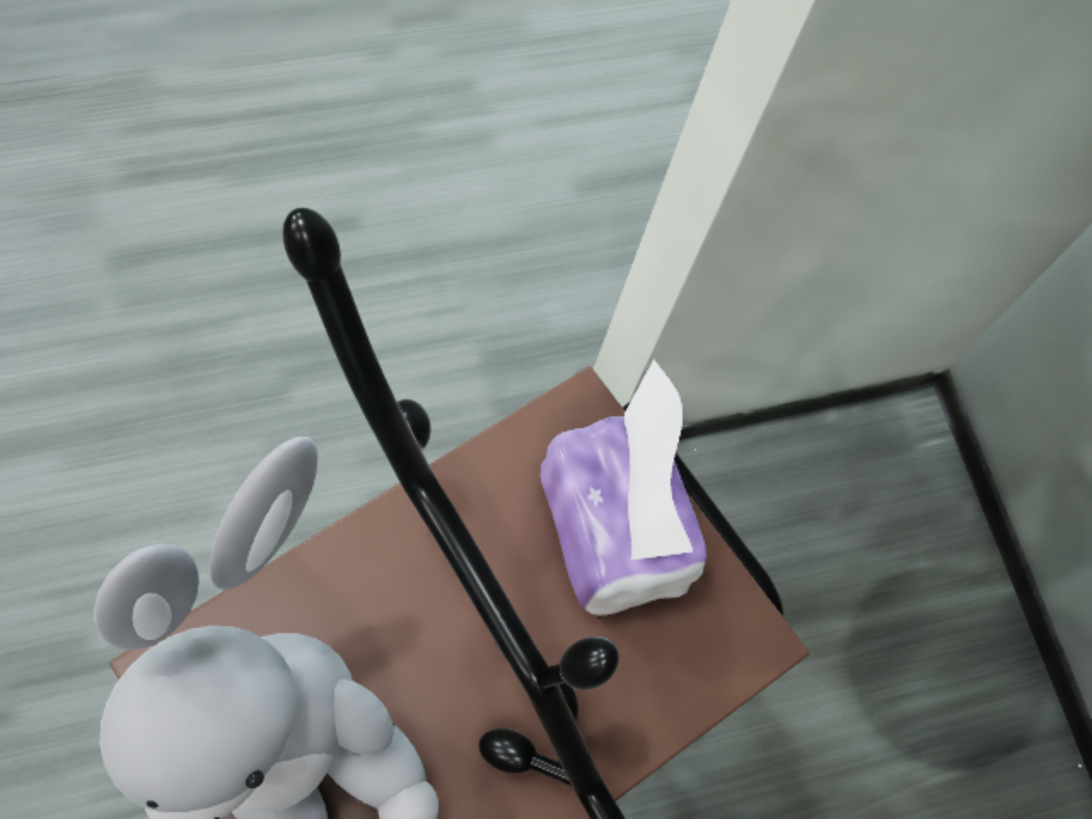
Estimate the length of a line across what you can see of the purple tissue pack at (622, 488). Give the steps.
Real span ≈ 13.9 cm
Endpoints: (605, 418), (650, 600)
Apparent span = √((650 - 605)² + (600 - 418)²) = 187 px
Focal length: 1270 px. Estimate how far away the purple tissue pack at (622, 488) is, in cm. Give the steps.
Depth = focal length · real span / apparent span = 1270 · 13.9 / 187 = 94.4 cm
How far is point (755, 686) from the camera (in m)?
0.97
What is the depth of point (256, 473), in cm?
64.3
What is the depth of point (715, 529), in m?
1.02
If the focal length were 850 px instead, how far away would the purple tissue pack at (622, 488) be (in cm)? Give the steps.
Depth = focal length · real span / apparent span = 850 · 13.9 / 187 = 63.2 cm
